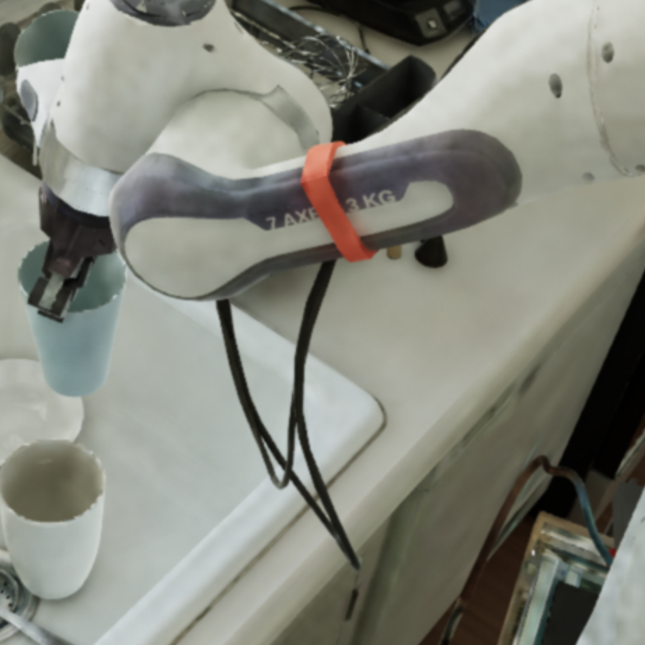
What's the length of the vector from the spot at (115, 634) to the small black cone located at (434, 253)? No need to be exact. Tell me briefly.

It's about 2 feet.

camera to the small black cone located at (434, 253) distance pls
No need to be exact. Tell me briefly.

5 feet or so.

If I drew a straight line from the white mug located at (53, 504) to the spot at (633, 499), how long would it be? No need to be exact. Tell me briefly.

My estimate is 2 feet.

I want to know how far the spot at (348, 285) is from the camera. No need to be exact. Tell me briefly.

Close to 5 feet.

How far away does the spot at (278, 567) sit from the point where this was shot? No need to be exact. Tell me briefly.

About 4 feet from the camera.

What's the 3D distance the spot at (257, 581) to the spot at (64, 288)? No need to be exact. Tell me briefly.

Approximately 1 foot.

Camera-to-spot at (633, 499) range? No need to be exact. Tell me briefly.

Roughly 5 feet from the viewpoint.

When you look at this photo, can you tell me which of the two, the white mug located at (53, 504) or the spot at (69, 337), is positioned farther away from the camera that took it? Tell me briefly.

The white mug located at (53, 504) is farther.

